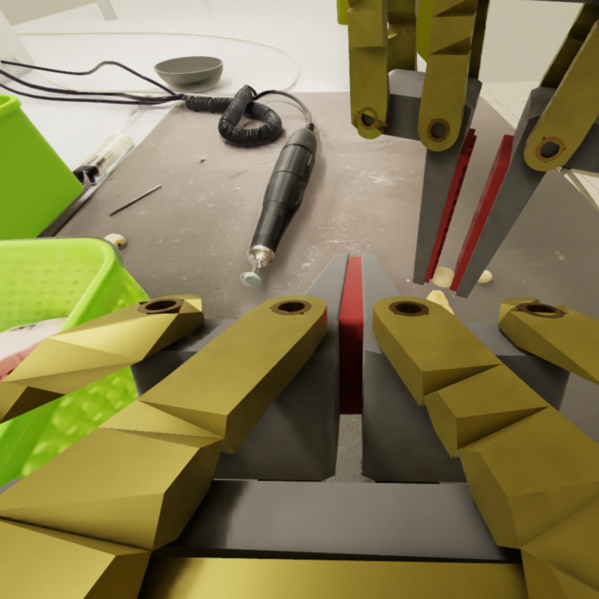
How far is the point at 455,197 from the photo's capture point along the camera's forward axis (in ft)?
0.284

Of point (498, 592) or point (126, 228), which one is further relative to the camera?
point (126, 228)

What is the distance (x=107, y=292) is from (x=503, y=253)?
20.6 centimetres

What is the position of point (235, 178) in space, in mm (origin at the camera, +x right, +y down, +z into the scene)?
(-48, -106, 270)

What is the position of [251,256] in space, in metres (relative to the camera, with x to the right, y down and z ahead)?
(-0.023, -0.026, 0.182)

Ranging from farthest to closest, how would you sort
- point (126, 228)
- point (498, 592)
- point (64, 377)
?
point (126, 228), point (64, 377), point (498, 592)

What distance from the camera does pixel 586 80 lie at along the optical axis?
48mm

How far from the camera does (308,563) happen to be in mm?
19

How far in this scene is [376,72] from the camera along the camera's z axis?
0.070 metres

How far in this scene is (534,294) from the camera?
14.9cm

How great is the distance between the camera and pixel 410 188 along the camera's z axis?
23.0 centimetres

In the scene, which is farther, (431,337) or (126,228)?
(126,228)

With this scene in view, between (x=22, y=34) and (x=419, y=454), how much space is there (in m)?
1.127

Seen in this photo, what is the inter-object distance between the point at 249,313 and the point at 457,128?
69mm

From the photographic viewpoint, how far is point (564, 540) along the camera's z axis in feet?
0.046

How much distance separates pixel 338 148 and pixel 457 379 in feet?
1.007

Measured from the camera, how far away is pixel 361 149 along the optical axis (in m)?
0.282

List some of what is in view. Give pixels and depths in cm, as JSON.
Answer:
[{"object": "black dental handpiece", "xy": [300, 165], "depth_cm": 22.5}, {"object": "grey bowl", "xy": [181, 76], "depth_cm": 41.1}]
